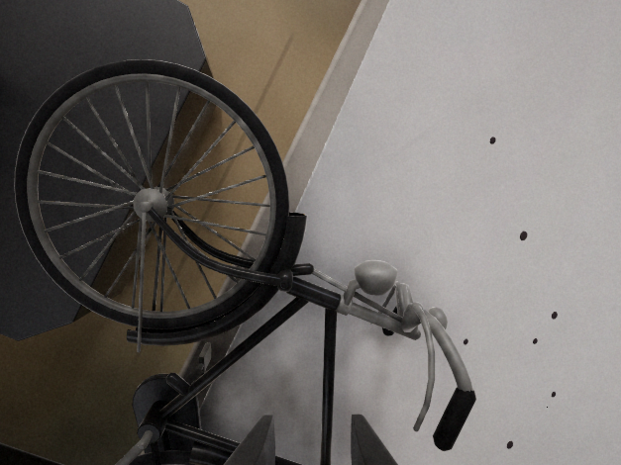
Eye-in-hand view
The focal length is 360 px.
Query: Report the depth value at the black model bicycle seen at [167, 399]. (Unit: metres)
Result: 0.111 m.
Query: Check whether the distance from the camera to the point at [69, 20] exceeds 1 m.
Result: No.
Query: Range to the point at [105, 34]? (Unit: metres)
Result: 0.566 m.
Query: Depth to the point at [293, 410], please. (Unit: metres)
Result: 0.129 m.
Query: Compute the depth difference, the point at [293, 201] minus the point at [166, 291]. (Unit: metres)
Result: -0.714 m.
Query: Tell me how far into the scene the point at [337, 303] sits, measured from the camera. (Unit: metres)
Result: 0.096 m.
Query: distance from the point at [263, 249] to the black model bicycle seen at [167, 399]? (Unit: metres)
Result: 0.059 m.
